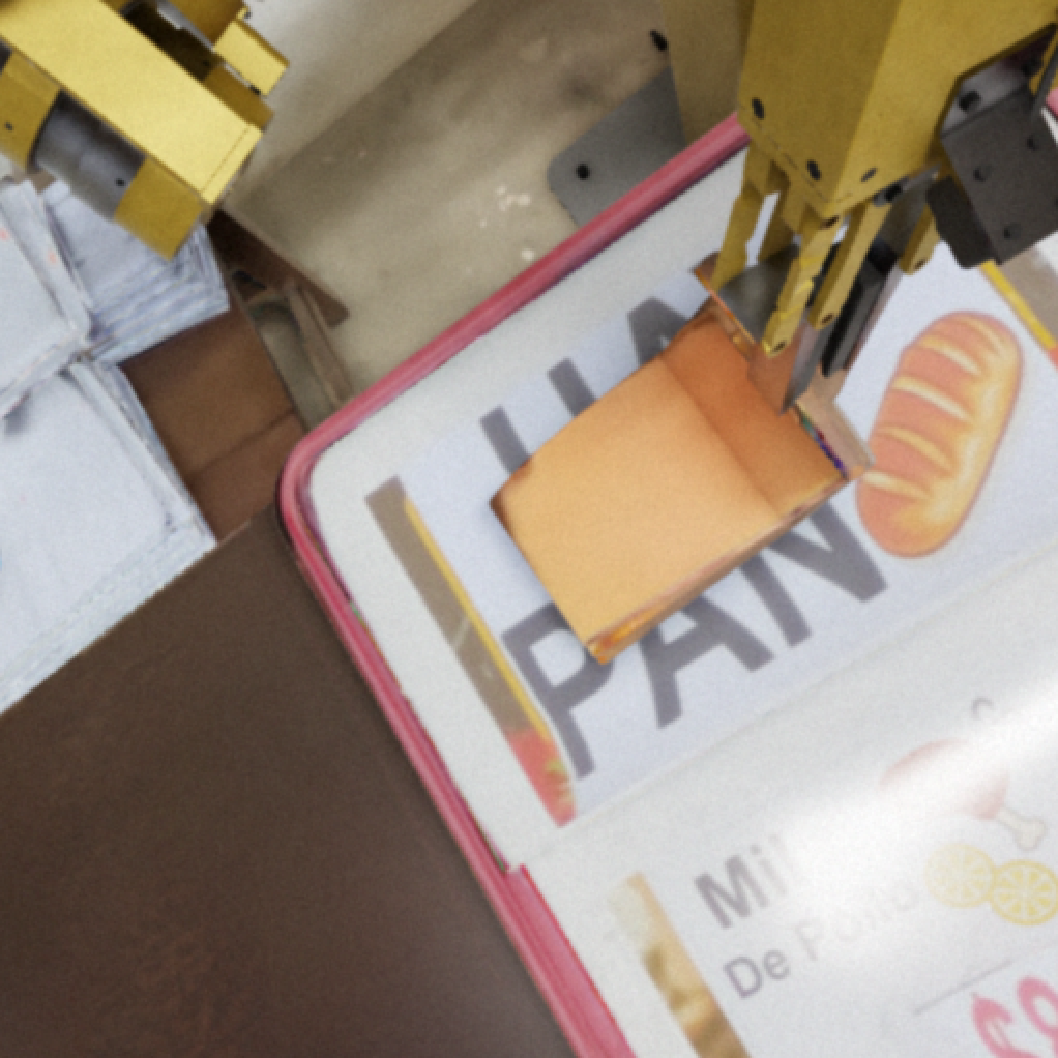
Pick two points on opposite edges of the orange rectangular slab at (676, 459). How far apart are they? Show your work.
Real span ≈ 10.8 cm
Edges: (617, 385), (753, 556)
Span in the image = √((753 − 617)² + (556 − 385)²) = 218 px
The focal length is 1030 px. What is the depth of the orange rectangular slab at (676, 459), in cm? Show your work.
Distance = focal length × real span / span in the image = 1030 × 10.8 / 218 = 51.0 cm
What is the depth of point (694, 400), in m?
0.504
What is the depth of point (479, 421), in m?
0.566
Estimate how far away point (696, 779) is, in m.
0.519
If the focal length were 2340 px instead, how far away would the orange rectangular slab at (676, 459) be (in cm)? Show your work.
Distance = focal length × real span / span in the image = 2340 × 10.8 / 218 = 115.9 cm
